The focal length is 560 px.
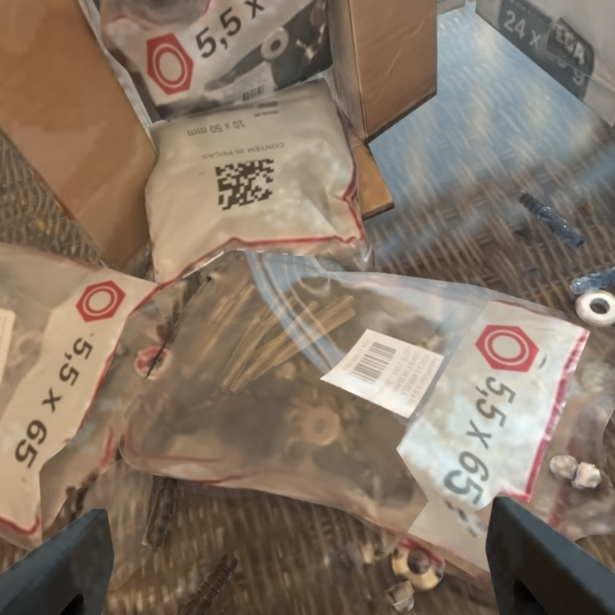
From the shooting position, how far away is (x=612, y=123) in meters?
0.386

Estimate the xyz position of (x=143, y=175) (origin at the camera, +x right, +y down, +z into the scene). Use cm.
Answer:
(-10.5, -8.5, 35.8)

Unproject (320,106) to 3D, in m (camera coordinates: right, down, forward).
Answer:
(0.009, -0.136, 0.375)

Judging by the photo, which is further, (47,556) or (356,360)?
(356,360)

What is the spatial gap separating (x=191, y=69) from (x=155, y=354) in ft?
0.562

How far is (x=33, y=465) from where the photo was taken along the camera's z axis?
0.276 metres

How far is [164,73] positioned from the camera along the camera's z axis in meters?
0.333

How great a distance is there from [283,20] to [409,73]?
110mm

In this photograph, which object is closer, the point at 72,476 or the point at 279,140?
the point at 72,476

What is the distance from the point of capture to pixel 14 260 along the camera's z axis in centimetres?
36.1

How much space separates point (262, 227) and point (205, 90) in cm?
10.4

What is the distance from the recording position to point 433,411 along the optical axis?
233mm

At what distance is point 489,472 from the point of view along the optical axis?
0.704 ft

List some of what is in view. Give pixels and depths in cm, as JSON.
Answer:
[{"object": "bright washer", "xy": [586, 311], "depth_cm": 31.1}, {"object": "container", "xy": [582, 54], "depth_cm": 37.5}, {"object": "white parts bag", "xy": [207, 175], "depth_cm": 33.3}]

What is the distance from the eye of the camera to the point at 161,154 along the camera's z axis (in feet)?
1.202

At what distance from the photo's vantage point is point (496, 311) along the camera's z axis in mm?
280

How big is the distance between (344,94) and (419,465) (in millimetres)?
301
